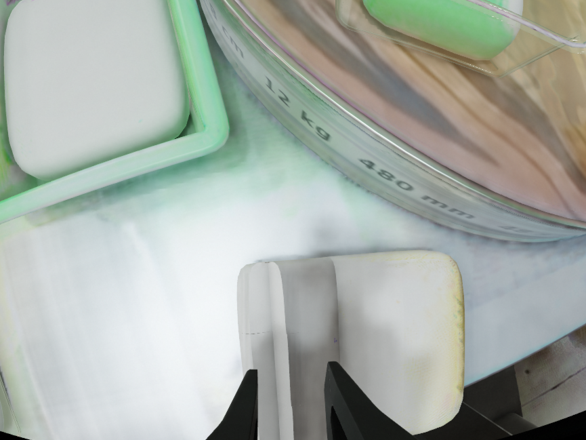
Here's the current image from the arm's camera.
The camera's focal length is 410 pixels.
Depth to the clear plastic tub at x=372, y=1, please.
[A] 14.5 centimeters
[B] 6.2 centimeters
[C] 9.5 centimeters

[A]

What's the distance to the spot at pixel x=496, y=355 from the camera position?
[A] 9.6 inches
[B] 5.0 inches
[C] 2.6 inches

[A]

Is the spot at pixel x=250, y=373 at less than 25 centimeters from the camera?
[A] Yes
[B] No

[A]

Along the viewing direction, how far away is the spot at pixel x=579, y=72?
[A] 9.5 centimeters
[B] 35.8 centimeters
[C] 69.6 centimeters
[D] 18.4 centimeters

[D]

